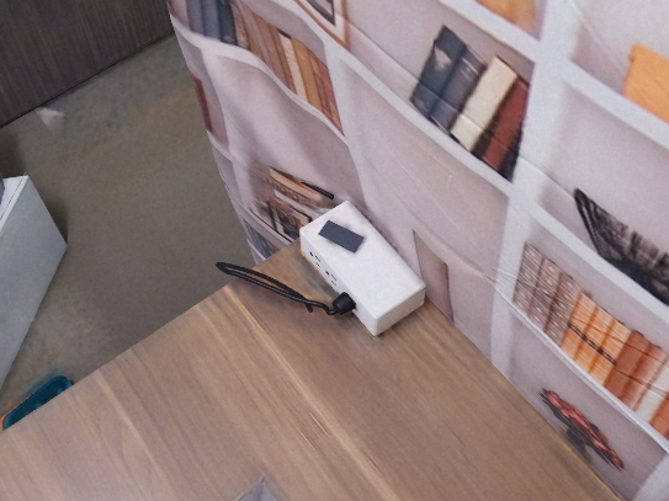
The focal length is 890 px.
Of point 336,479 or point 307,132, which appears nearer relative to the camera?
point 336,479

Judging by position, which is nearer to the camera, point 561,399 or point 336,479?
point 561,399

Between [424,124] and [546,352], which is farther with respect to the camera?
[546,352]

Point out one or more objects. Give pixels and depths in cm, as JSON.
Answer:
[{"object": "white power outlet box", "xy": [357, 245], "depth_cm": 96.8}]

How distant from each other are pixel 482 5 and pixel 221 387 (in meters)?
0.539

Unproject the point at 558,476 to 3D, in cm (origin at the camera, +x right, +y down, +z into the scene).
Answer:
(22.1, 22.3, 88.5)

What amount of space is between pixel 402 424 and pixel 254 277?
23.6 cm

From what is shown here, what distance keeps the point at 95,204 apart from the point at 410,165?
150.7 centimetres

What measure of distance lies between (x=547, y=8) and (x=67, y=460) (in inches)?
26.17

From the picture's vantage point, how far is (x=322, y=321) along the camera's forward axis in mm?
976

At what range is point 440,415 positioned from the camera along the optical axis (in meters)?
0.920

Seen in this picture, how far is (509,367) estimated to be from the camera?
893mm

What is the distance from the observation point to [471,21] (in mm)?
559

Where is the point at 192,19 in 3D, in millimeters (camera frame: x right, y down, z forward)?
(-149, -243, 923)

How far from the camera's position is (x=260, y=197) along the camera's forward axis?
1.144 meters

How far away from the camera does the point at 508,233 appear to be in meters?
0.695

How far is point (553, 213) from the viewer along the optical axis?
0.625m

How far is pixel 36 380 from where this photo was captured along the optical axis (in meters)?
1.885
